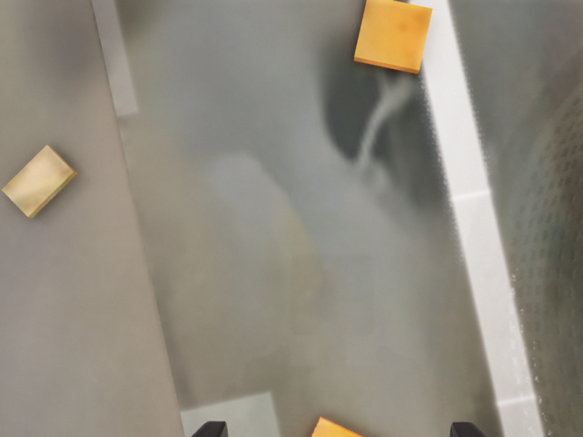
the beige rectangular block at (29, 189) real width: 1.0 centimetres.
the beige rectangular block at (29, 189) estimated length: 1.7 centimetres.
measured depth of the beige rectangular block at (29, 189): 19.7 centimetres.
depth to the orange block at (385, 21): 19.2 centimetres.
